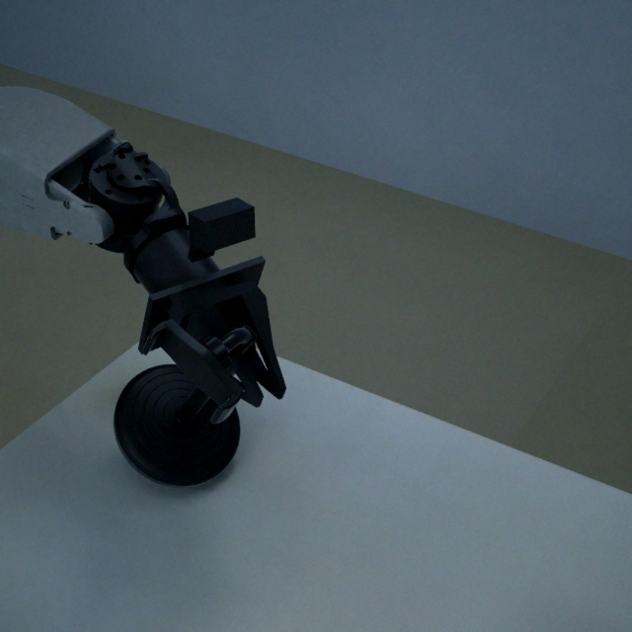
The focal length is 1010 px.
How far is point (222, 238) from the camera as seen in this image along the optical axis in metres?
0.710

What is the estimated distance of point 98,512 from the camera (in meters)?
0.844

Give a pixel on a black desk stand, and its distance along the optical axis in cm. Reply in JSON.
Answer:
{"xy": [166, 447], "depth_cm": 85.1}

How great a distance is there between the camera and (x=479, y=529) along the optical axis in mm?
850

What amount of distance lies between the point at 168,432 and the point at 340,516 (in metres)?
0.163

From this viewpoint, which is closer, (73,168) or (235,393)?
(235,393)

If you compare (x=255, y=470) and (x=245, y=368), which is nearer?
(x=245, y=368)

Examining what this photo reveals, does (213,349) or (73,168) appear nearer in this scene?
(213,349)

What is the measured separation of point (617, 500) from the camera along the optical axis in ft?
2.916

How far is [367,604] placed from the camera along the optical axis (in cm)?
77.8

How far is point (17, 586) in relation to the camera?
775mm

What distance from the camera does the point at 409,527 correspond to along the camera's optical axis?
33.38 inches

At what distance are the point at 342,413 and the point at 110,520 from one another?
0.249m

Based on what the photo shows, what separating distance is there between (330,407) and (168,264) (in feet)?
0.891

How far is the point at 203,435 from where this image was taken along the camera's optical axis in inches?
34.20

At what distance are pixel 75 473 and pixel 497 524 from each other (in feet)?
1.207

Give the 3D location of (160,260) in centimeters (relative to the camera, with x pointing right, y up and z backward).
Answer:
(-12.0, 4.3, -77.4)

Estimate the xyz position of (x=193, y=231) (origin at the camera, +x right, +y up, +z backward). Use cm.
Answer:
(-8.7, 6.0, -71.2)
